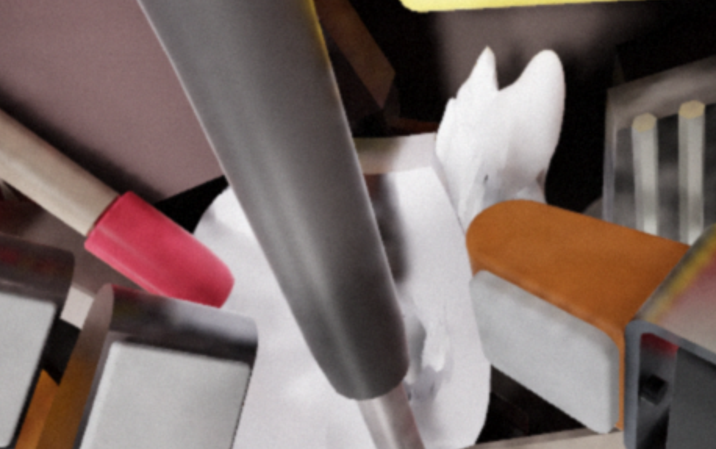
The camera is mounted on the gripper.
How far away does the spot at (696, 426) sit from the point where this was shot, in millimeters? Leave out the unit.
82
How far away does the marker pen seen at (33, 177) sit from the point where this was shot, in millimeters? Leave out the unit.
125
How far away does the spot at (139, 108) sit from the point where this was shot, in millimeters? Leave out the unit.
124
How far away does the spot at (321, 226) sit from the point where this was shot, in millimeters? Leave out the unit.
94
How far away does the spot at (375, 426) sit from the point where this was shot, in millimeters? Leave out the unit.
130
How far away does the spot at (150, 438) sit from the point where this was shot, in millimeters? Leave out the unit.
108
